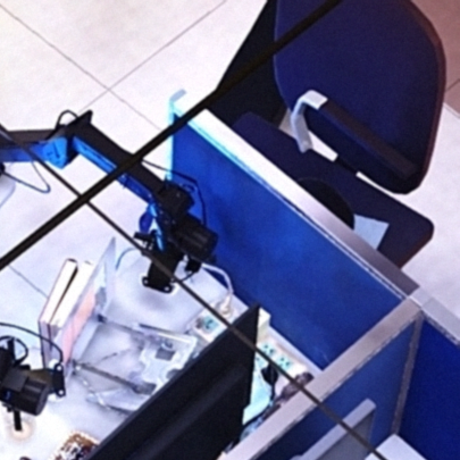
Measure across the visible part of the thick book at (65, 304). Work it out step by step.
Physical size ≈ 16.4 cm
Endpoints: (49, 335), (90, 262)
Size in the image = √((90 − 49)² + (335 − 262)²) = 84 px
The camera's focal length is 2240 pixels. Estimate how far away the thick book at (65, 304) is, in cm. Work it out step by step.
Depth = focal length × physical size / size in the image = 2240 × 16.4 / 84 = 437.3 cm
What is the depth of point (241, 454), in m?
3.758
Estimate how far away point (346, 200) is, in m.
4.925
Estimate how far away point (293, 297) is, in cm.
425.7
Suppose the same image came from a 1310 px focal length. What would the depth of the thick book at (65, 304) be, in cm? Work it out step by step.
Depth = focal length × physical size / size in the image = 1310 × 16.4 / 84 = 255.8 cm
